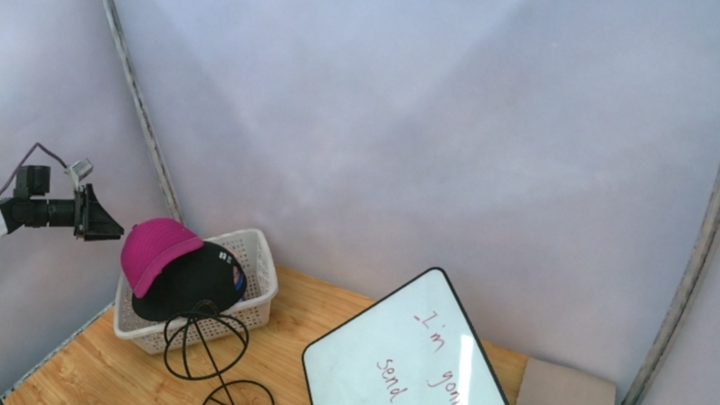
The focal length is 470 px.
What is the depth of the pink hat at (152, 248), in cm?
96.5
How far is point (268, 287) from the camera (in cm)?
99.3
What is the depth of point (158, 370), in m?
0.955
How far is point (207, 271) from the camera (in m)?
0.876
